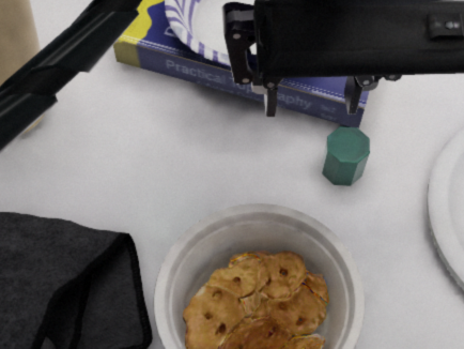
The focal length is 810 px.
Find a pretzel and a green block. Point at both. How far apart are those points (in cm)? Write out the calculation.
Pretzel: at (220, 318), depth ≈ 61.3 cm
Green block: at (340, 147), depth ≈ 71.0 cm
Difference across the image ≈ 15.4 cm
Depth difference = 71.0 - 61.3 = 9.7 cm
Straight-line distance = √(difference across the image² + depth difference²) = √(15.4² + 9.7²) = 18.2 cm
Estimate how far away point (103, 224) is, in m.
0.680
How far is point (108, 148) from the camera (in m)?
0.724
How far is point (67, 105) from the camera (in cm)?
74.5
